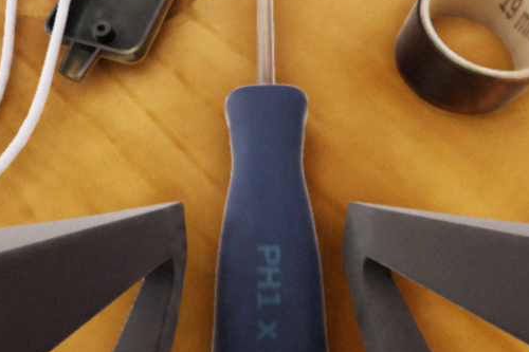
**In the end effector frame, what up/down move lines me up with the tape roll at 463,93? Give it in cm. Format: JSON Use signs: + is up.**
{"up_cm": 3}

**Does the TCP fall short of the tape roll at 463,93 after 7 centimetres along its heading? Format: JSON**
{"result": false}

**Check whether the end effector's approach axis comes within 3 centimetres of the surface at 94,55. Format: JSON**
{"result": false}

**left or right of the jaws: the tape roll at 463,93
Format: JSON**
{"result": "right"}

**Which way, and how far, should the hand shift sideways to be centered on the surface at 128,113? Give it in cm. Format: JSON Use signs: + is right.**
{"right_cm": -4}

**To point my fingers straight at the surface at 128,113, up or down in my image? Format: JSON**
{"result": "up"}

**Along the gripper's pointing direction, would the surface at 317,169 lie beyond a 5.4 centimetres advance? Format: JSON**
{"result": false}

